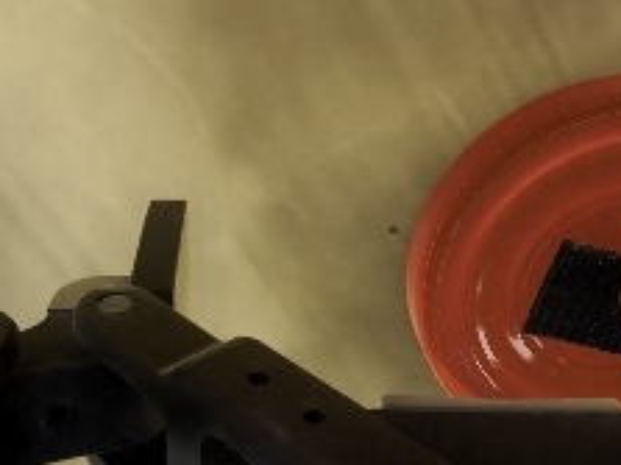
In three-dimensional space, how far apart are pixel [226, 399] and pixel [112, 324] in mm?
Answer:
Roughly 27 millimeters.
Identify the one closer to the camera: pixel [87, 360] or pixel [226, 399].
Answer:
Pixel [226, 399] is the nearer one.
Along the viewing direction, how far away is pixel [182, 332] in mm?
Answer:
Pixel [182, 332] sits about 107 millimeters away.
What's the depth to pixel [112, 324] in mm?
Answer:
108 millimeters.
Tell me the distance from the viewpoint to pixel [472, 449]. (in mm)
Answer:
It's 94 millimeters away.
how far pixel [160, 391] from pixel [87, 360]
(in mm)
Answer:
It's about 16 millimeters.
